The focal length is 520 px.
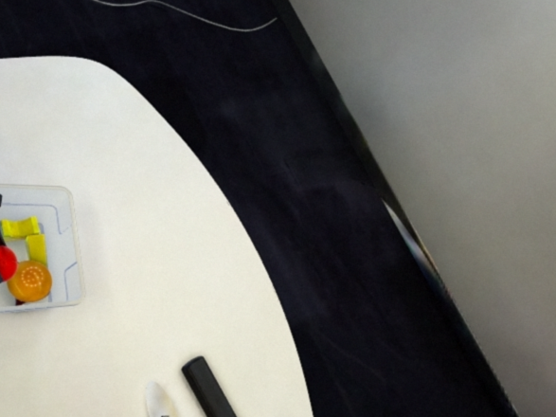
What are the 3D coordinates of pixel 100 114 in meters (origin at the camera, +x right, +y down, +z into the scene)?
(-0.373, -0.198, 1.061)

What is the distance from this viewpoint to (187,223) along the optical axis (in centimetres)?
108.1

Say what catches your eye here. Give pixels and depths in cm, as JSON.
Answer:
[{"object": "yellow arch", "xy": [7, 227], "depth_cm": 82.0}]

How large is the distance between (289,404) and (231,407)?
0.502ft

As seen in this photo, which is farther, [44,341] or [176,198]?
[176,198]

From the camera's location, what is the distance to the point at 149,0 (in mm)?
2344

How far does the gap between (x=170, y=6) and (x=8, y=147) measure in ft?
5.616

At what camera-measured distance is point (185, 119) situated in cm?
219.6

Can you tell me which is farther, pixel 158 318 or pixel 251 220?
pixel 251 220

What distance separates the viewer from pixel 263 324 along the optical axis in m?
1.095

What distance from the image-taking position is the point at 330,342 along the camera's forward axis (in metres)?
2.181

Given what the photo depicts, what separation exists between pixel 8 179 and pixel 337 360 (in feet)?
5.328

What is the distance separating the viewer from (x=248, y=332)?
106.5cm

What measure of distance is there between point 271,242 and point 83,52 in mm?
1083

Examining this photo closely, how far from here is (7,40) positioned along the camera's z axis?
6.026 ft

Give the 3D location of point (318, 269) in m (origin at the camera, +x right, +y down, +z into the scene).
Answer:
(0.172, 0.271, 2.311)

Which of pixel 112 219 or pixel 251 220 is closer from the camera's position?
pixel 112 219

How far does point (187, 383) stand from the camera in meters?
0.938
